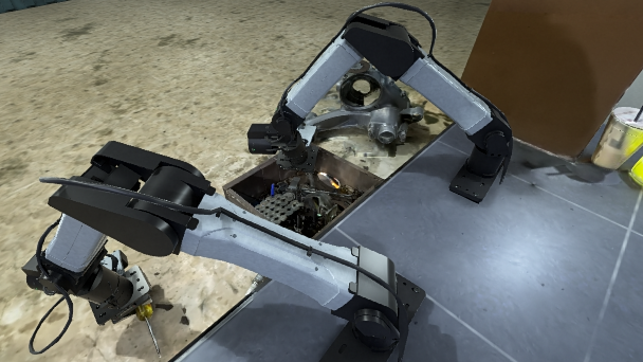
1. Compare the depth of pixel <360, 113> and the plastic container at <634, 127>; which is closer to the camera?
plastic container at <634, 127>
2. Guess how far the grey mechanical casting at <380, 122> is from the lens. [centimetres] A rough figure will do. Leave out the unit.
104
3. Looking at this photo, is pixel <362, 288> or the grey perforated plate at <274, 200> farther from where the picture was taken?
grey perforated plate at <274, 200>
